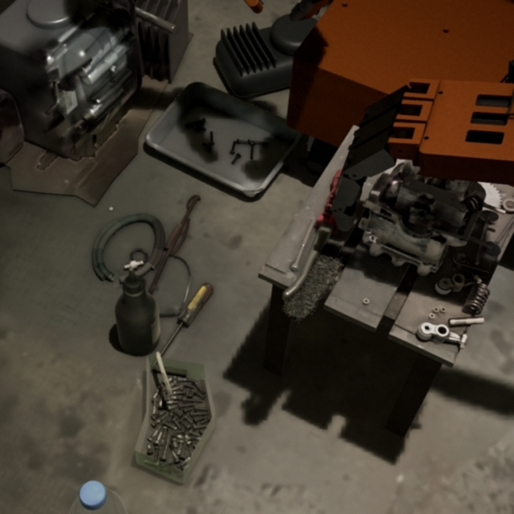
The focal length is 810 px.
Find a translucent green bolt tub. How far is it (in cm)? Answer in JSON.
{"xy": [163, 368], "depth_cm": 127.2}
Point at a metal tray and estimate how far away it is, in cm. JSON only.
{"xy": [264, 163], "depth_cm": 159.1}
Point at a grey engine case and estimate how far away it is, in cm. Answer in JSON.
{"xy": [87, 76], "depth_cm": 140.7}
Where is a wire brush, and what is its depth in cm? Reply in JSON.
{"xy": [316, 285], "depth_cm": 102.9}
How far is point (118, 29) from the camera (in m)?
1.45
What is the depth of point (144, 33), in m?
1.65
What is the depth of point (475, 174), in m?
0.84
